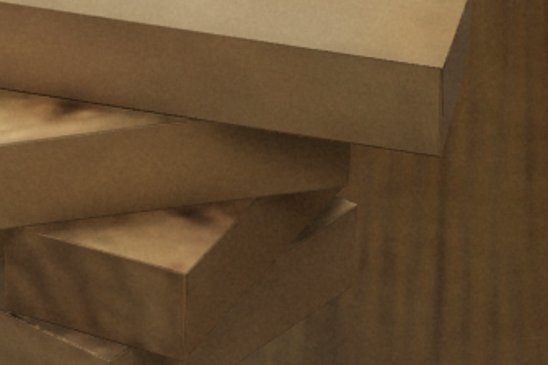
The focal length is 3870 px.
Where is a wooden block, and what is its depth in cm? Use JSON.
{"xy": [144, 289], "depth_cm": 54.9}
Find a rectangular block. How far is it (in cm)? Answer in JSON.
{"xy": [168, 54], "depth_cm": 55.1}
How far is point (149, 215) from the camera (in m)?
0.559
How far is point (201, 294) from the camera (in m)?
0.552
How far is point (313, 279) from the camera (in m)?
0.590
